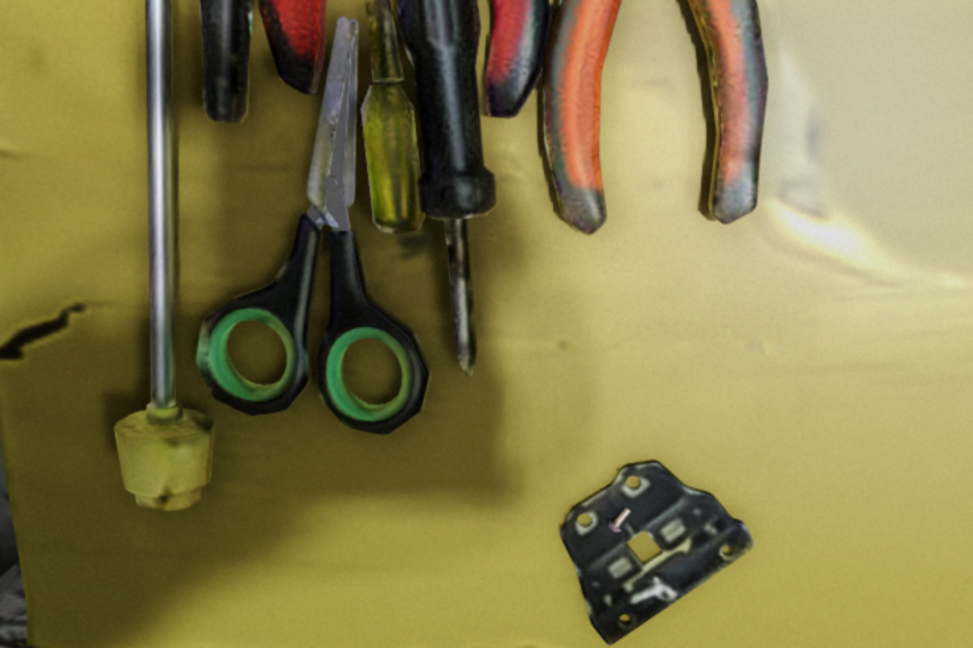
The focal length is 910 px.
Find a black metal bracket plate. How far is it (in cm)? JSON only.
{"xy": [697, 528], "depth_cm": 30.5}
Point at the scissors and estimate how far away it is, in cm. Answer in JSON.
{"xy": [350, 276], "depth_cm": 27.7}
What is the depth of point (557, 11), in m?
0.248
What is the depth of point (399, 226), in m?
0.265
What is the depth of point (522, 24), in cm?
24.9
